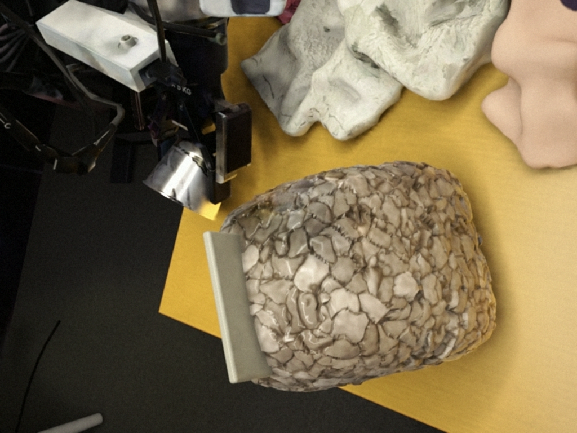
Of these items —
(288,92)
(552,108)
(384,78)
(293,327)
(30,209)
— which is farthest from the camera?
(30,209)

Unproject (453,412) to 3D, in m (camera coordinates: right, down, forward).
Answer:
(0.132, 0.156, 0.538)

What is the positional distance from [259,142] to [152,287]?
116.4 cm

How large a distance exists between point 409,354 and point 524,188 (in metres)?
0.18

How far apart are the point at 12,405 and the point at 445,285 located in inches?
75.80

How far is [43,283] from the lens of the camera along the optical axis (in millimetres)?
2032

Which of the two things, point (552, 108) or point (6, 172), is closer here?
point (552, 108)

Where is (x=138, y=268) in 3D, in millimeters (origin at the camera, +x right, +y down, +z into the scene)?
(-402, 138, 1809)

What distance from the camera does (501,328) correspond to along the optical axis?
525mm

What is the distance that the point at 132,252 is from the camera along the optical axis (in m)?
1.83

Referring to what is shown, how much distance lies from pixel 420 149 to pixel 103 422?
4.931ft

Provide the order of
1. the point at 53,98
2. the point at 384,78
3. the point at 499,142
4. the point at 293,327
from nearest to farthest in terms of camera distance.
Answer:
the point at 293,327 < the point at 499,142 < the point at 384,78 < the point at 53,98

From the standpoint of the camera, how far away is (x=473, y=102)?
561 millimetres

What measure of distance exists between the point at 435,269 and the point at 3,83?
547 mm

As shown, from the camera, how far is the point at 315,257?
1.338 ft

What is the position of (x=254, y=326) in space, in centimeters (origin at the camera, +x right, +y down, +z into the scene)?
(-2.1, 6.8, 41.7)

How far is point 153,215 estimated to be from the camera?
180.2 cm

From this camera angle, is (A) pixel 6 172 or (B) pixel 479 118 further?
(A) pixel 6 172

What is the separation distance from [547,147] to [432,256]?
0.14m

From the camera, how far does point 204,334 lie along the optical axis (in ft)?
5.42

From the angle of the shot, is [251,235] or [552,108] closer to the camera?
[251,235]

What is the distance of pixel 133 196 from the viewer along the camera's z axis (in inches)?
73.09

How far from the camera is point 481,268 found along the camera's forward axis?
49.8 cm
